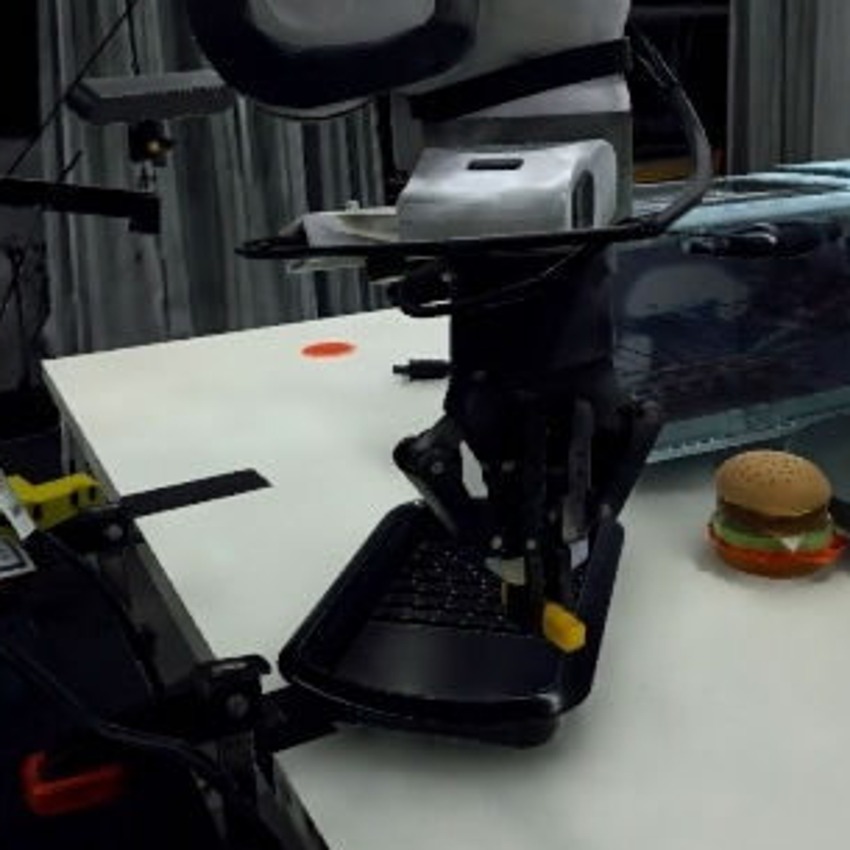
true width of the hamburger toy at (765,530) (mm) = 68
